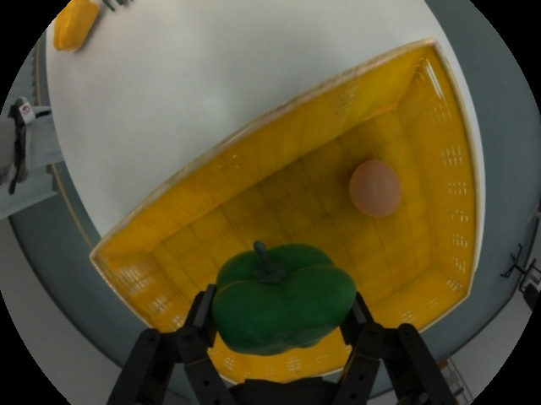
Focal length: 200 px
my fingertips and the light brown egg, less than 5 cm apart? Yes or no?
No

